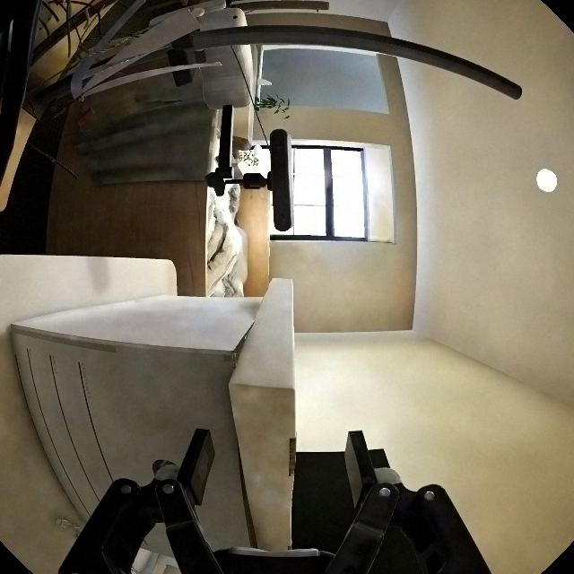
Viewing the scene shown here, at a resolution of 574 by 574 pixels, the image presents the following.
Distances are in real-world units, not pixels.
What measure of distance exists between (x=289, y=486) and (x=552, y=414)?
162.6 cm

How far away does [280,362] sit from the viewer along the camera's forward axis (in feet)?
0.609

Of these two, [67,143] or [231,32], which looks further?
[67,143]

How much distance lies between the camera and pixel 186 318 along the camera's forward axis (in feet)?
0.834

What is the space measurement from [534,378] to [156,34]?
2.222 metres

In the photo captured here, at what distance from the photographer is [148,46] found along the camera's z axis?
221mm

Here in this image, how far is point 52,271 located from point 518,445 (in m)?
1.547

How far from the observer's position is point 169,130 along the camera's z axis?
0.676m

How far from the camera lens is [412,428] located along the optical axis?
1018mm

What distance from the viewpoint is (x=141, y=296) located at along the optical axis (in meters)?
0.476

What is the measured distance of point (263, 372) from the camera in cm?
16.9

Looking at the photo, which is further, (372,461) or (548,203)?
(548,203)

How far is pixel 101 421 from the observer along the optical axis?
0.563ft

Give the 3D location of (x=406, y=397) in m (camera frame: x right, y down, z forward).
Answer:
(0.690, 0.639, 1.324)

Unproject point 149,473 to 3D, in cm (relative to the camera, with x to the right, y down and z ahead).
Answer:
(-12.5, 16.9, 17.4)

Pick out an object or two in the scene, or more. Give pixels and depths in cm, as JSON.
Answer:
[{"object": "white box lid", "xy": [274, 368], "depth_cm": 17.6}, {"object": "grey draped cloth", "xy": [130, 154], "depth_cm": 67.7}]

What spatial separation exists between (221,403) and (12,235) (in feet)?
4.321

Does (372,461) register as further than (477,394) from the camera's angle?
No
